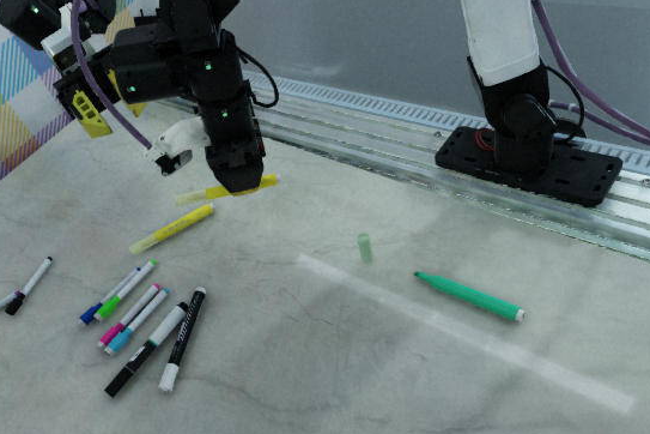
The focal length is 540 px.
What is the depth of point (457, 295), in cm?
58.3
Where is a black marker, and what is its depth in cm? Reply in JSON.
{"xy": [184, 332], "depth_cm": 65.8}
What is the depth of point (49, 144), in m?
1.075
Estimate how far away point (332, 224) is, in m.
0.714
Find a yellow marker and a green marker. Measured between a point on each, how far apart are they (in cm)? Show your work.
Yellow marker: at (175, 228), depth ≈ 78.7 cm
Green marker: at (492, 301), depth ≈ 56.0 cm
Offset in the image plane ≈ 37.7 cm
Depth offset = 78.7 − 56.0 = 22.7 cm
Total distance = √(offset in the image plane² + depth offset²) = √(37.7² + 22.7²) = 44.0 cm
